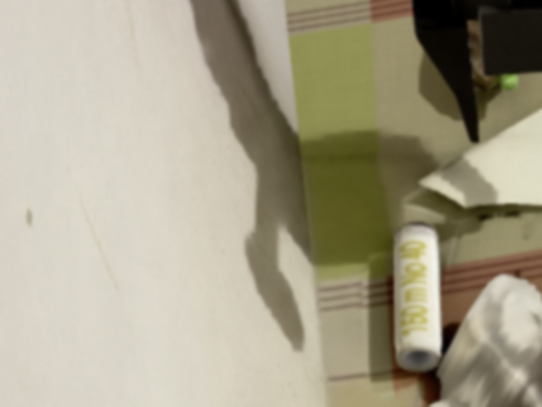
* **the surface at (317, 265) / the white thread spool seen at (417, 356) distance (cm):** 7.3
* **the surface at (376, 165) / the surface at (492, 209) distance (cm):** 6.2
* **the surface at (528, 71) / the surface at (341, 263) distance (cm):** 20.9
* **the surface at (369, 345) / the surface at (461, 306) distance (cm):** 4.2
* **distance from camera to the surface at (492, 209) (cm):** 99.8
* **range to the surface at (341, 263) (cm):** 99.8
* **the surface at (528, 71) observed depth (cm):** 81.1
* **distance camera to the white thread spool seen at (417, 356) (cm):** 95.2
